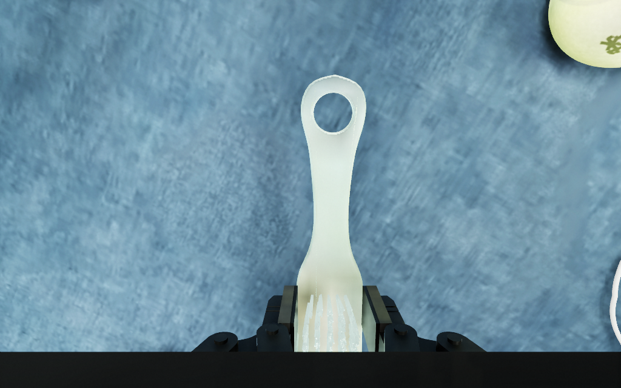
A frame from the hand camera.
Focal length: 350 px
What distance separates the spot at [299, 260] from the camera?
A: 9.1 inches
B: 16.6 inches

A

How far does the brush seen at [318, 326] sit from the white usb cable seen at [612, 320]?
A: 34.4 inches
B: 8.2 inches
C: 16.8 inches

B

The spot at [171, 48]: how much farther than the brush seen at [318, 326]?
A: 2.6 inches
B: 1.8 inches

B

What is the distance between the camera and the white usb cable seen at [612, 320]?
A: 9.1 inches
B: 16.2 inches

A

